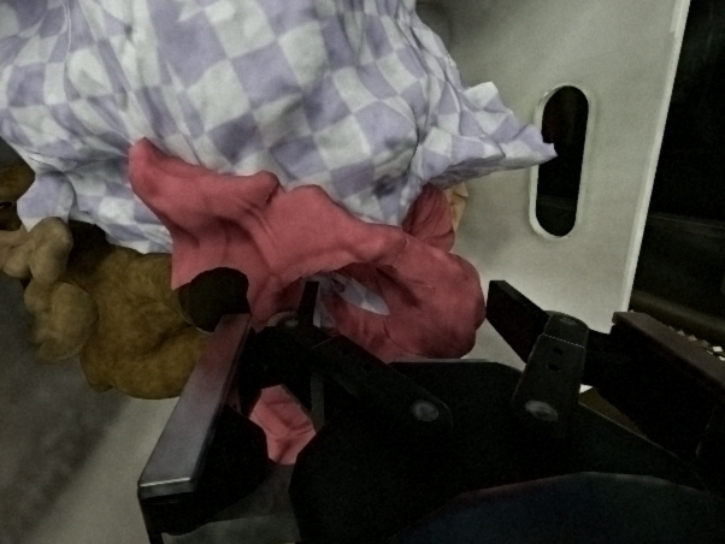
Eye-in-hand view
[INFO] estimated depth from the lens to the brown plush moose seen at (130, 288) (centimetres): 15.0
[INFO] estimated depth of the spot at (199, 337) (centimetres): 16.3
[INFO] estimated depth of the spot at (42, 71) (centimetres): 10.3
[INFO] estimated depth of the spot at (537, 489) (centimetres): 4.0
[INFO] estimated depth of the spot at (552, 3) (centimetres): 18.0
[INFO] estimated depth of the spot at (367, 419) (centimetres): 7.7
